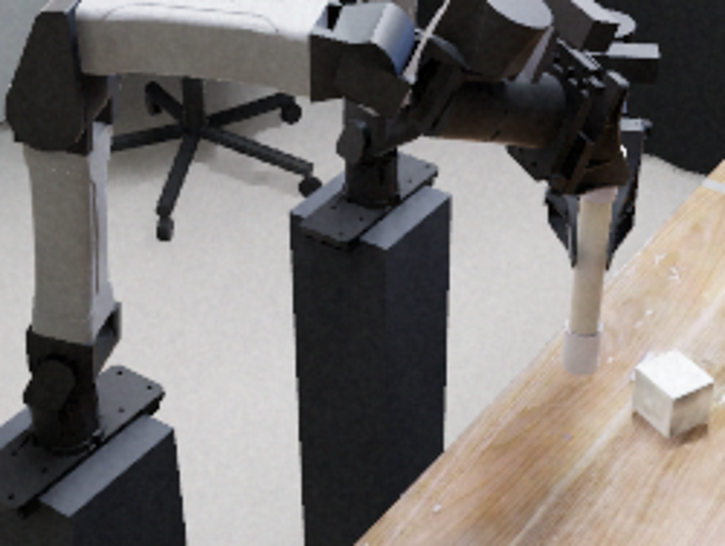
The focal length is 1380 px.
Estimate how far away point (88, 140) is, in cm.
107.6
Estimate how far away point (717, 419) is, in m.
1.320
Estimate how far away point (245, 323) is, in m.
2.866
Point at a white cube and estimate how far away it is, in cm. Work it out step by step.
Pixel: (668, 393)
Endpoints: (639, 366), (705, 421)
Apparent size = √((705 − 639)² + (421 − 366)²) = 86 px
Actual size ≈ 8.1 cm
Depth = focal length × actual size ÷ apparent size = 1380 × 8.1 ÷ 86 = 130.0 cm
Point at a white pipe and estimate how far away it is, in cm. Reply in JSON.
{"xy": [578, 326], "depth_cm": 120.2}
